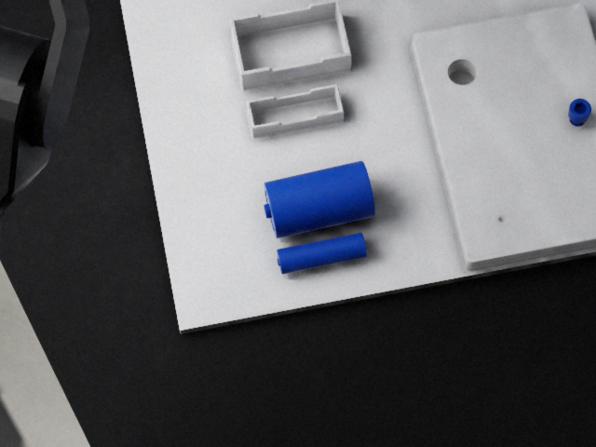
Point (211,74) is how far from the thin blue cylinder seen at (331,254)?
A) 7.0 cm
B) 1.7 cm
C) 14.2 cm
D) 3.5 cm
C) 14.2 cm
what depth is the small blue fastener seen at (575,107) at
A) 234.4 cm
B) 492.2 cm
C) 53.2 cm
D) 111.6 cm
D) 111.6 cm
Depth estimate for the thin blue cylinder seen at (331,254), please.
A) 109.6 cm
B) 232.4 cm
A) 109.6 cm
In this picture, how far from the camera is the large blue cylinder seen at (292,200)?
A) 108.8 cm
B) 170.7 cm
A) 108.8 cm
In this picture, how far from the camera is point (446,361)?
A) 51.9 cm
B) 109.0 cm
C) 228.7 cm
B) 109.0 cm
